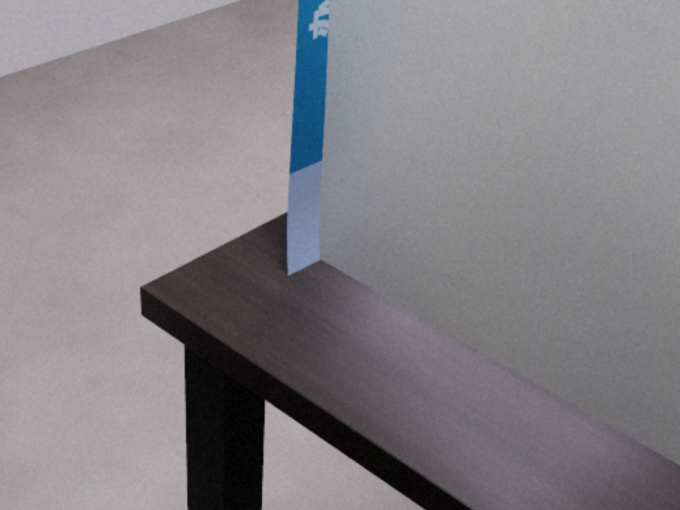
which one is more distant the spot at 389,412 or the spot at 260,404 The spot at 260,404.
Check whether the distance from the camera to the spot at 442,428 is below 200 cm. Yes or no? Yes.
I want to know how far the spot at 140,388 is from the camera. 180.3 cm.
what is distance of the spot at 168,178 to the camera 229.9 cm.
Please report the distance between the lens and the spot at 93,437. 171.4 cm.
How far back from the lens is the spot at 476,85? 65.6 cm.
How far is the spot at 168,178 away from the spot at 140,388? 61.1 cm.
